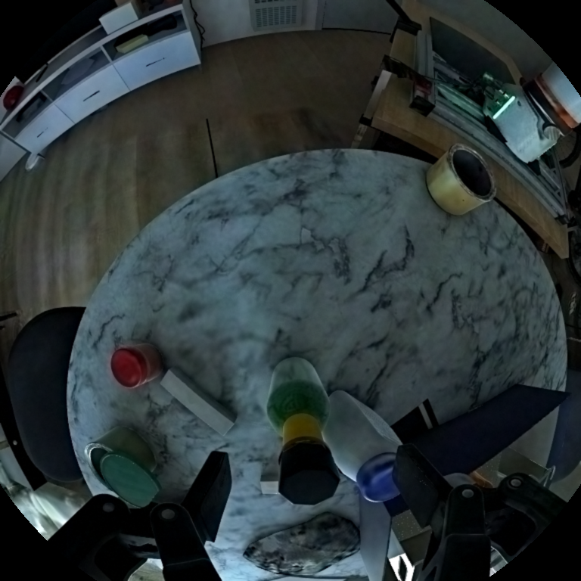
The axial distance from the jaws to the open container near <462, 193> is 11.8cm.
In the left-right direction, the light grey rectangular block near <199, 399> is displaced from the claw by 11.0cm left.
The lateral shift required before the jaws line up with the open container near <462, 193> is 19.7cm right.
Pointing the fingers straight at the red lid jar near <151, 359> calls for a shift of 16.1cm left and 1.0cm up.
The gripper-frame vertical offset from the gripper line to the dark grey mottled slab near <292, 552> comes out to 30.2cm down.
In the pointing direction, the distance still to close between the jaws and the light grey rectangular block near <199, 399> is 14.1cm.
In camera coordinates, the dark grey mottled slab near <292, 552> has a depth of 20.2cm.
